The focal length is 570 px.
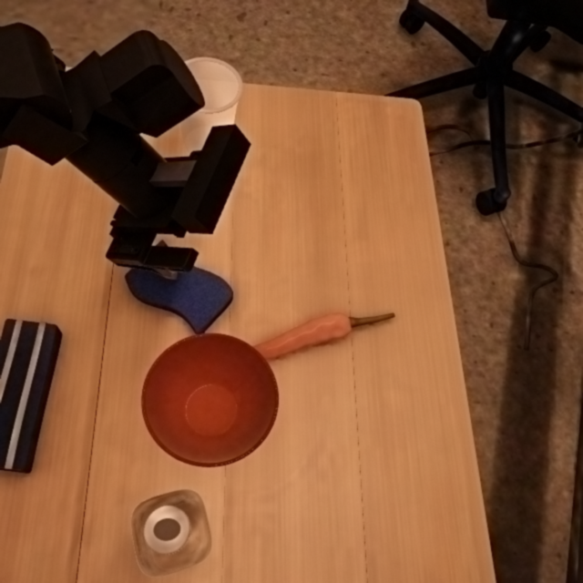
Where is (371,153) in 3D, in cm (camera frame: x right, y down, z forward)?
(11.9, -20.6, 84.8)

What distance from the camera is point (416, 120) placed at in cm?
88.7

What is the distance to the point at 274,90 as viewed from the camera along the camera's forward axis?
87.2cm

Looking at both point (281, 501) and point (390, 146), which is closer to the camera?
point (281, 501)

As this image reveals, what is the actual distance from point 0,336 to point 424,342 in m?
0.52

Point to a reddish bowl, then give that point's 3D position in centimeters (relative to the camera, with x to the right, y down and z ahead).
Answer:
[213, 382], at (-9.1, 10.6, 66.4)

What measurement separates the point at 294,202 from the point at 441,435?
363mm

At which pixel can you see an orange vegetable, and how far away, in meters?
[342, 322], 0.700 meters

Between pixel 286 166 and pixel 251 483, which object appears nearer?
pixel 251 483

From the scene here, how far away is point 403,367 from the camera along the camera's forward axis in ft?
2.35

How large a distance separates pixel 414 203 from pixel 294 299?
239 millimetres

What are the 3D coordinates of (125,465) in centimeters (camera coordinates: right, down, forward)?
(-18.3, 19.1, 62.4)

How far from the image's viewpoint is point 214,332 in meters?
0.70

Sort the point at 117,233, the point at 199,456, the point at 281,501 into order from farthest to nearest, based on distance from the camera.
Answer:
the point at 281,501 → the point at 199,456 → the point at 117,233

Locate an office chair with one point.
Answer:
(489, 78)

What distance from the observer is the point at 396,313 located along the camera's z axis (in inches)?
29.33

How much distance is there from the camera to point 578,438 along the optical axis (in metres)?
1.19

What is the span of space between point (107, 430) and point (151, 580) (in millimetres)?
163

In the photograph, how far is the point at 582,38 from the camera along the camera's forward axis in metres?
1.03

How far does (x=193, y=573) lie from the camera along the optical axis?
0.59 metres
